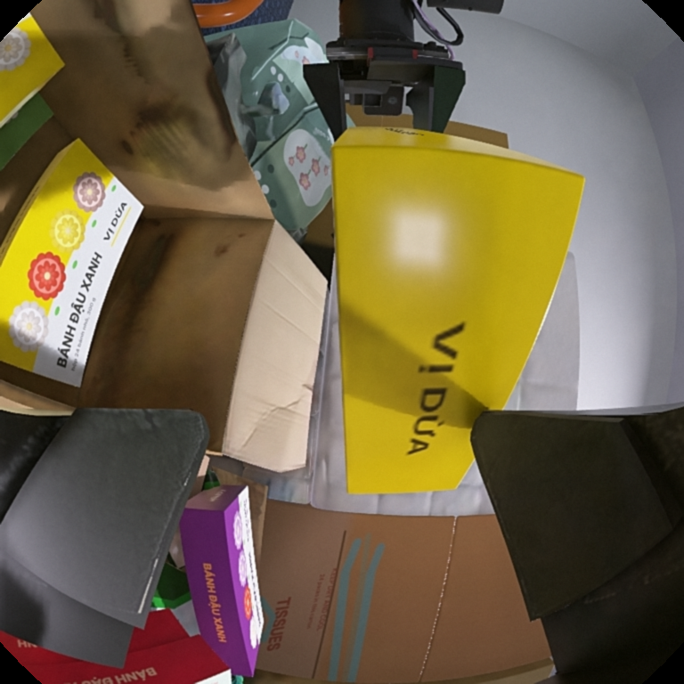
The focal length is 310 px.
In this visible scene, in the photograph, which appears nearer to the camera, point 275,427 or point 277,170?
point 275,427

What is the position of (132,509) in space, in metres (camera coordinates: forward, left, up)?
(0.050, 0.045, -0.036)

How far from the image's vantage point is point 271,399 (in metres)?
0.340

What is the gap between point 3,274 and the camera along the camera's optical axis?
15.2cm

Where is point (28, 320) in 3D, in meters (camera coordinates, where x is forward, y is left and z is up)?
(0.184, 0.289, 0.020)

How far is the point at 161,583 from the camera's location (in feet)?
0.772

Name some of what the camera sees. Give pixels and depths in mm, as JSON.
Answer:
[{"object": "yellow product box", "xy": [482, 253], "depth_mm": 57}, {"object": "purple product box", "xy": [226, 586], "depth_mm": 238}]

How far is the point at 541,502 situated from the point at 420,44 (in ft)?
0.765

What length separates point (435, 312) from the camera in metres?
0.067

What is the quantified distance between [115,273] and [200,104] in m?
0.248

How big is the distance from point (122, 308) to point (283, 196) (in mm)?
513

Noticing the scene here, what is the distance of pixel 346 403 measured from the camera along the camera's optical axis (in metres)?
0.087

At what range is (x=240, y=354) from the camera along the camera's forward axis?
0.301 metres

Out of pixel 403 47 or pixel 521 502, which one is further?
pixel 403 47

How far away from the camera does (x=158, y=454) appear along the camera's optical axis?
0.209ft

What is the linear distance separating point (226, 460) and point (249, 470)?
60 millimetres

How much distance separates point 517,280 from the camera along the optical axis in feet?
0.197
